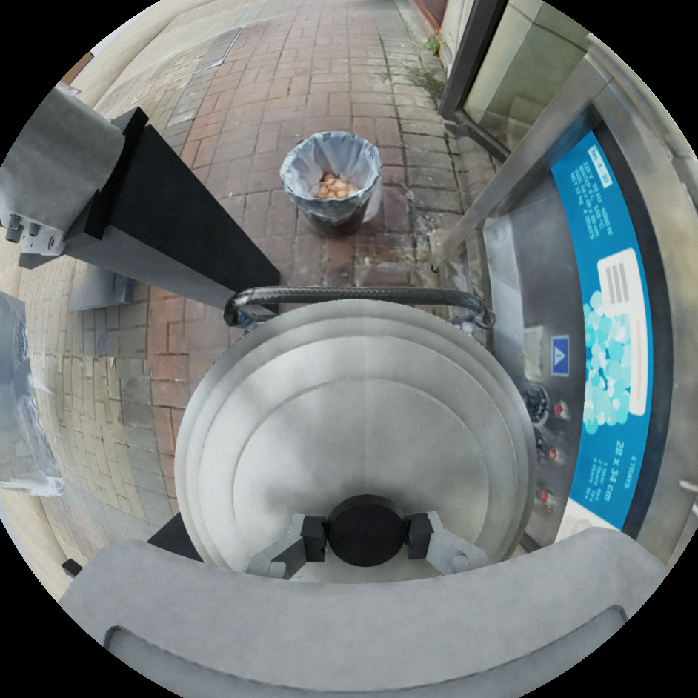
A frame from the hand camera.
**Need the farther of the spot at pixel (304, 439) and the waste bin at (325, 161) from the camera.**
the waste bin at (325, 161)

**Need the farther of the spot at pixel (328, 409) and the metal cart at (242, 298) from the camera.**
the metal cart at (242, 298)

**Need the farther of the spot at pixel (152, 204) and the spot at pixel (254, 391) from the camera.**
the spot at pixel (152, 204)

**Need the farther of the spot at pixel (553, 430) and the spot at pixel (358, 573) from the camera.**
the spot at pixel (553, 430)

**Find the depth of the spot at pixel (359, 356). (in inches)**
6.2 inches

